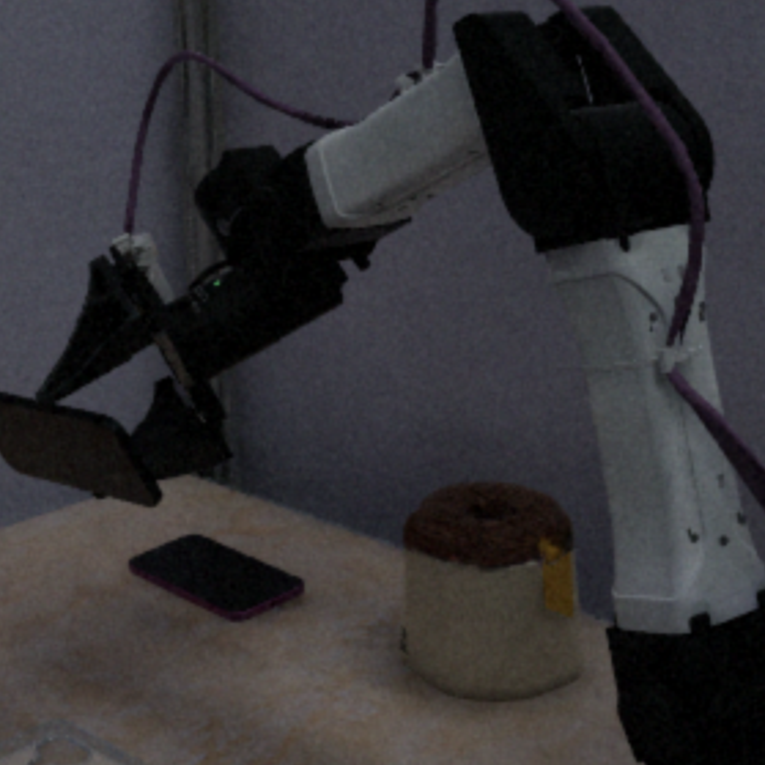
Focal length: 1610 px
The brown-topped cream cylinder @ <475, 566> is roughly 11.6 centimetres across.
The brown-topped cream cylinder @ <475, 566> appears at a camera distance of 102.7 centimetres.
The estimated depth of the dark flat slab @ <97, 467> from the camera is 98.2 centimetres.
